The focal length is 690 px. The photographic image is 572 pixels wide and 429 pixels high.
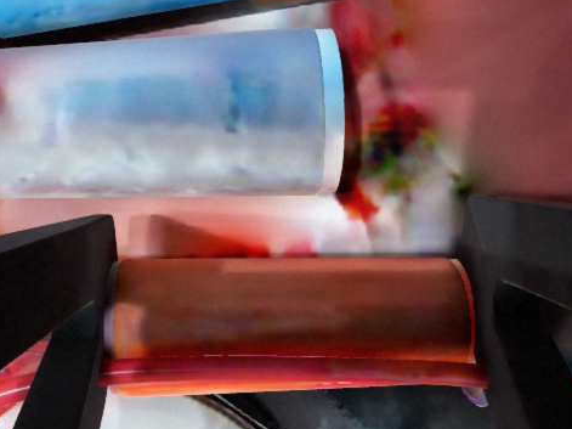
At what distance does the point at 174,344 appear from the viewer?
0.291 feet

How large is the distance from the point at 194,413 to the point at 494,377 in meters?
0.06

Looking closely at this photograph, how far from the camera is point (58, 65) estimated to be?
8.5 cm

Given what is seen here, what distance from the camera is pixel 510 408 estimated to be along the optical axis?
3.27 inches

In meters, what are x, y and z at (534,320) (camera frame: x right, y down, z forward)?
(0.031, 0.013, 0.087)

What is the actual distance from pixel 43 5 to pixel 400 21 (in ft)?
0.17

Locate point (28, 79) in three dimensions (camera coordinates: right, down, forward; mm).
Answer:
(-32, -17, 84)

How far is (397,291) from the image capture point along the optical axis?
9.4cm

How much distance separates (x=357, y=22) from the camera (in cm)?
10.6

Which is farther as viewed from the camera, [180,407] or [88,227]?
[180,407]

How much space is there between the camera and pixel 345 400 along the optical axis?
130mm

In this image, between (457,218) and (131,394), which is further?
(457,218)

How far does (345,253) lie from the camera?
0.11 metres

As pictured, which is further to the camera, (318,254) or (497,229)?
(318,254)

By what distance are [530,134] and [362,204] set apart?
2.9 centimetres

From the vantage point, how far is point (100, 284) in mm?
87

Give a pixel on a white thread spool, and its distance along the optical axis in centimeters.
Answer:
[50,95], 8.4 centimeters
